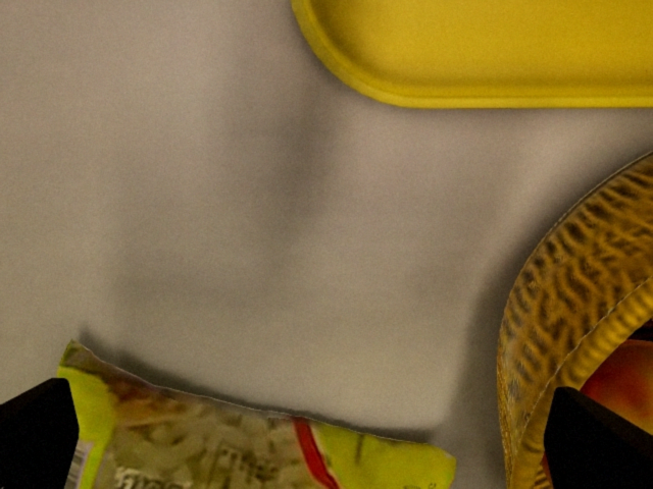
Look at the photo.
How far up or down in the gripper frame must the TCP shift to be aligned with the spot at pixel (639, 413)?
Down by 2.5 inches

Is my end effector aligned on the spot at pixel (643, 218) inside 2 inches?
No

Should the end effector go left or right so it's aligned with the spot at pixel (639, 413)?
Right

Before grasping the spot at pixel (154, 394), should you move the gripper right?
No

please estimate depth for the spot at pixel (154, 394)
10.0 inches

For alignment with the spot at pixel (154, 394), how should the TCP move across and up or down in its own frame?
Left by 2.8 inches, down by 3.7 inches

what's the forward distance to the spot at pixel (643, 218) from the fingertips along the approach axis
3.2 inches

